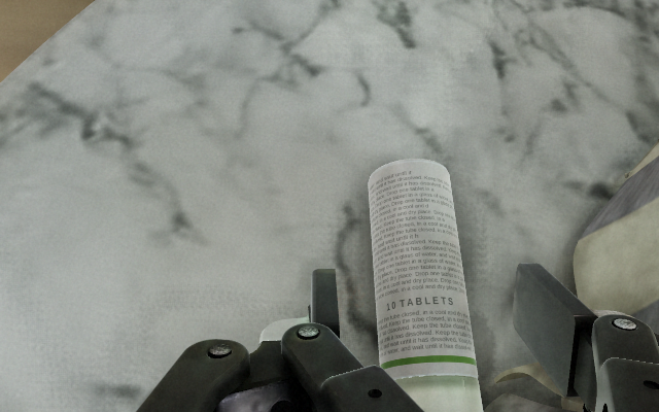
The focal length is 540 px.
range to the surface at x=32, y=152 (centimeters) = 21.1
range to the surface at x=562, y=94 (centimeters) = 22.4
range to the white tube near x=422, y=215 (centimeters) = 17.0
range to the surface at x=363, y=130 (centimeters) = 21.6
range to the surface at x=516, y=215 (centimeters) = 20.1
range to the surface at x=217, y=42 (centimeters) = 23.4
